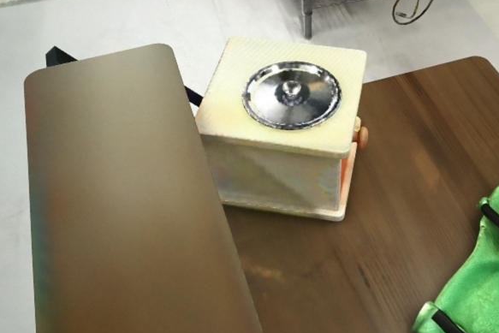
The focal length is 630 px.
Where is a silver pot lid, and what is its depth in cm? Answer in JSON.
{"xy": [290, 107], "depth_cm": 60.8}
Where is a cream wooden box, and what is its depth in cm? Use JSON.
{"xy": [274, 183], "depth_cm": 63.5}
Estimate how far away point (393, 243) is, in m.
0.635
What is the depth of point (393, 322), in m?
0.577
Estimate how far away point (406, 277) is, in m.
0.608
